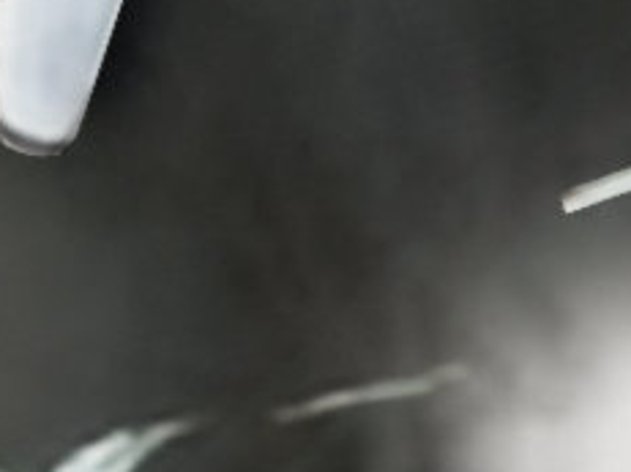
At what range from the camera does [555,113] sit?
2.66 inches

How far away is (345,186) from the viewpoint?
7.1 centimetres

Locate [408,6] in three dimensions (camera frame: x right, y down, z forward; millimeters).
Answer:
(6, -14, 66)

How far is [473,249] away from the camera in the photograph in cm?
7.1

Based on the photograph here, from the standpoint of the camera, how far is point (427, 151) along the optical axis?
0.228 ft

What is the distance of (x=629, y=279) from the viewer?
0.071 meters

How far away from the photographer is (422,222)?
0.071 metres

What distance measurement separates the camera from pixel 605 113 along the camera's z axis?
0.221 feet

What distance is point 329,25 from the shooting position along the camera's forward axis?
67 mm

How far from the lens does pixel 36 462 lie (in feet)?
0.266

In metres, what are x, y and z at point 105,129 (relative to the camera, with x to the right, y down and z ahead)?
(-0.014, -0.007, 0.071)
